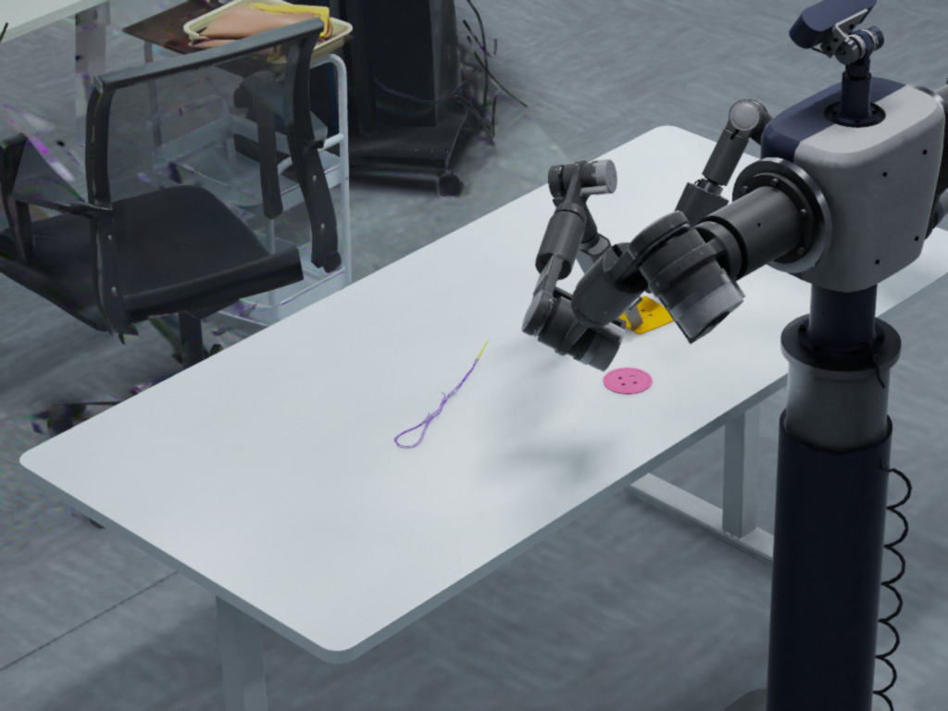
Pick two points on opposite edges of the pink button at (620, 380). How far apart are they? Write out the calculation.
Physical size ≈ 8.2 cm
Endpoints: (602, 380), (652, 380)
Apparent size = 652 − 602 = 50 px
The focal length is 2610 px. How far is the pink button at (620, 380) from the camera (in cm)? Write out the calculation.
Depth = focal length × physical size / apparent size = 2610 × 8.2 / 50 = 428.0 cm
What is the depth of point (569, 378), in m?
4.34
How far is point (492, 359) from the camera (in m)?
4.40
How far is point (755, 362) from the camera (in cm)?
436.7
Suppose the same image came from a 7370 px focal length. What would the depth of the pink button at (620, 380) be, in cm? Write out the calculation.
Depth = focal length × physical size / apparent size = 7370 × 8.2 / 50 = 1208.7 cm
